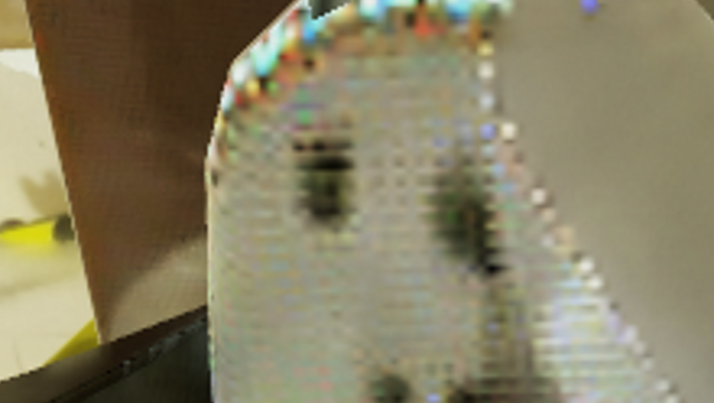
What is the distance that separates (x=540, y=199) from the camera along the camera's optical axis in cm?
4.8

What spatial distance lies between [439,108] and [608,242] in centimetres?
1.9

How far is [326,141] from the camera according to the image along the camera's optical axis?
0.163ft

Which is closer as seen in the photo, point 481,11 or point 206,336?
point 481,11

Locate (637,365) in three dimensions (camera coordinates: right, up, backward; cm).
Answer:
(2.7, -1.6, -5.2)

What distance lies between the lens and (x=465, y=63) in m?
0.045

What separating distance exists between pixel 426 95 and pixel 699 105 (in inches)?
0.90

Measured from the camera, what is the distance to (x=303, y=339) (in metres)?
0.058

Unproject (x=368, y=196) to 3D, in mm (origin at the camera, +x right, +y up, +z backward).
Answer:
(2, 1, -51)

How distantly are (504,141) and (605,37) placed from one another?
12 mm

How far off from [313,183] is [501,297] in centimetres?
2.0

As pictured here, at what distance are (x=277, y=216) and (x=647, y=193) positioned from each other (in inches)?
1.29

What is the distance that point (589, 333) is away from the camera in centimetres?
5.2

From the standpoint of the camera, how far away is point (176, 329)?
0.064 metres

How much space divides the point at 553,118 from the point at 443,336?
23 mm

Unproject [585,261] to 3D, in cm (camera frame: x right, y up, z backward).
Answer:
(2.1, -0.5, -4.9)

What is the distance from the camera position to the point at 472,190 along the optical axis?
49mm

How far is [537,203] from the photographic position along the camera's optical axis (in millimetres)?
48

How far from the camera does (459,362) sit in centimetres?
5.5
